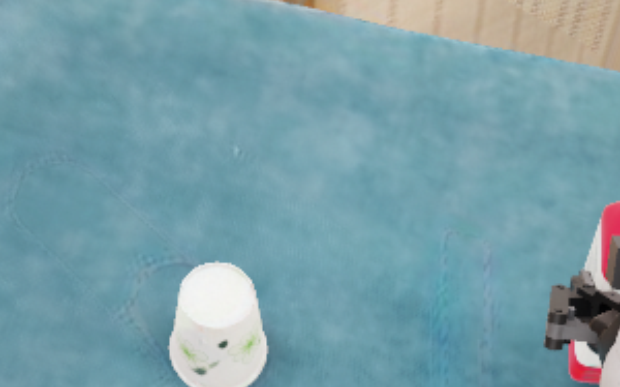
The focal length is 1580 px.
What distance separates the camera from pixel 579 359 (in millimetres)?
1096

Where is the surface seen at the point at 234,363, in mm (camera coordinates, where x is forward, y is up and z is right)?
(1142, -122, -54)

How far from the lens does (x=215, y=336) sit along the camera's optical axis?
1.112 m

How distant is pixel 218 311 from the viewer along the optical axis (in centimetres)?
111.9

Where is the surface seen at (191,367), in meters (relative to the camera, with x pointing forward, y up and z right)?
(1.154, -0.126, -0.086)

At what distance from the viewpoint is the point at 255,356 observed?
3.802 ft

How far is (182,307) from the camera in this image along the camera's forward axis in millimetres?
1113

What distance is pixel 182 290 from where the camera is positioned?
112.7 cm

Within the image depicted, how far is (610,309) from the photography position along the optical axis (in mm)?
1005

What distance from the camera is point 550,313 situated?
971mm

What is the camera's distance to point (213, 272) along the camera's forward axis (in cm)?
113.7
